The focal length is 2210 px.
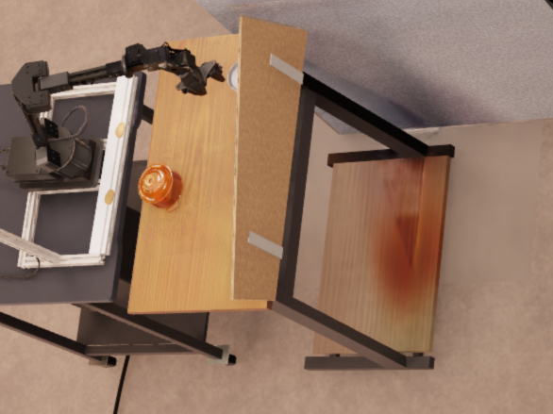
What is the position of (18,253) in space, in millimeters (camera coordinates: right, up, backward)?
(-564, -101, -4825)

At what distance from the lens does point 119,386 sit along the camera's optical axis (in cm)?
541.2

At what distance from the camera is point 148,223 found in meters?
4.600

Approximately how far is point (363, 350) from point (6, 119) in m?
0.955

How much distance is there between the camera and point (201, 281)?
4.483 meters

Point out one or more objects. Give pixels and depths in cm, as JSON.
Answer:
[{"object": "orange transparent lid", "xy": [153, 177], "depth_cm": 454.3}, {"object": "reddish-brown pot", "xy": [169, 204], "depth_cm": 457.3}]

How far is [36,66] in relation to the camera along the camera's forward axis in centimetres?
440.1

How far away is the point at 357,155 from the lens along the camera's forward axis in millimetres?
5198

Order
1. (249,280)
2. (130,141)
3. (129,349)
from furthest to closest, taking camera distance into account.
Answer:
(129,349) > (130,141) > (249,280)

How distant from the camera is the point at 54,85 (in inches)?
172.72

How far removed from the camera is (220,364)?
5.232 metres

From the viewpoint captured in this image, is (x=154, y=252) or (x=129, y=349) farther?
(x=129, y=349)

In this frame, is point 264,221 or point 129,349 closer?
point 264,221

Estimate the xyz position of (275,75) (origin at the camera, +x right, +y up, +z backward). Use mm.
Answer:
(-3, 263, -4436)

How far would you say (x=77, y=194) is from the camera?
4781mm

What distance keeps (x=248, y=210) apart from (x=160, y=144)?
39.1 centimetres

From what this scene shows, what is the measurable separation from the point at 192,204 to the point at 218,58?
31.8cm

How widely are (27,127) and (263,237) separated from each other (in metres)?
0.795
